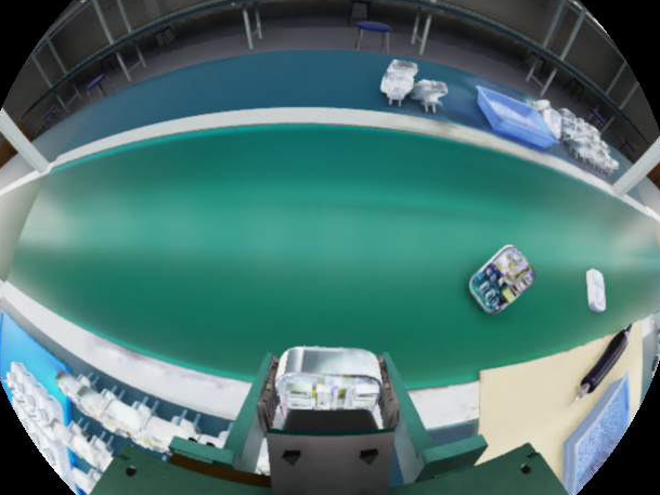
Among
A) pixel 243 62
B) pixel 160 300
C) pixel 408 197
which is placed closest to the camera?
pixel 160 300

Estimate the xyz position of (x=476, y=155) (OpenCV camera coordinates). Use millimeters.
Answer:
(283, -177, 388)

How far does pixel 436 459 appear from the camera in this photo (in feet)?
0.18

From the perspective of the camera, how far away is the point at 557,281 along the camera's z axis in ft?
0.94

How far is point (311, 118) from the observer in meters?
0.40

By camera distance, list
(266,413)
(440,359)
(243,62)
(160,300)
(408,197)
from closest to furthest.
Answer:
(266,413), (440,359), (160,300), (408,197), (243,62)

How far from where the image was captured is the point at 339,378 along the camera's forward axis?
0.11m

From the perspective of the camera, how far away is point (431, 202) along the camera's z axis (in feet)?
1.10

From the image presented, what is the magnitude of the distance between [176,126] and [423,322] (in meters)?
0.59

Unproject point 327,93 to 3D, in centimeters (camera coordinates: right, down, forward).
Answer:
(-0.3, -32.5, 44.4)

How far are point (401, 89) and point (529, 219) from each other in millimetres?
349

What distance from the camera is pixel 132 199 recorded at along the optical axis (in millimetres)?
336

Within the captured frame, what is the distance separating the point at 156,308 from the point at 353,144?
1.287ft

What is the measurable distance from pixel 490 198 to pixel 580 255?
259mm

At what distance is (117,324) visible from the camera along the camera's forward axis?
9.76 inches

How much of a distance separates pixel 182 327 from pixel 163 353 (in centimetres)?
4.8

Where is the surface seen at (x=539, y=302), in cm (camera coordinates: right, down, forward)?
(32.4, 8.6, 27.2)

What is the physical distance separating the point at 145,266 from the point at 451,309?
42.7 centimetres

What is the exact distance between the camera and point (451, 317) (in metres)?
0.27

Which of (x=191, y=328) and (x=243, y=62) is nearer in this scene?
(x=191, y=328)

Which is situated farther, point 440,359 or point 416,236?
point 416,236

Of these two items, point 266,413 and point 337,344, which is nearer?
point 266,413

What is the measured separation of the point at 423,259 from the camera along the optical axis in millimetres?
299
